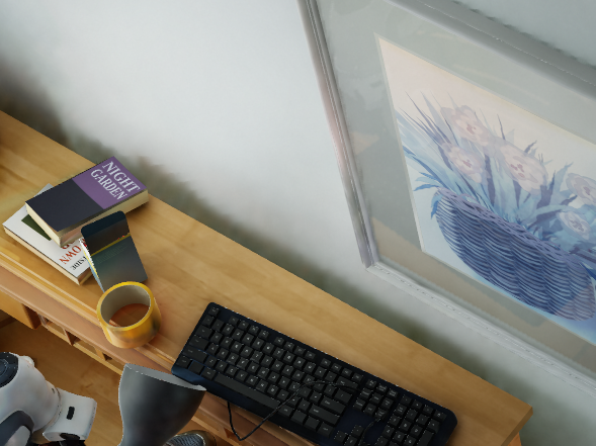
### How wide is the yellow tape roll @ (140, 292) from the gripper's point of view?
0.09 m

### I want to know how far the dark grey desk lamp is from the camera.
3.57 m

### Q: distance between the book @ (30, 231) and the yellow tape roll @ (140, 292)?
0.24 m

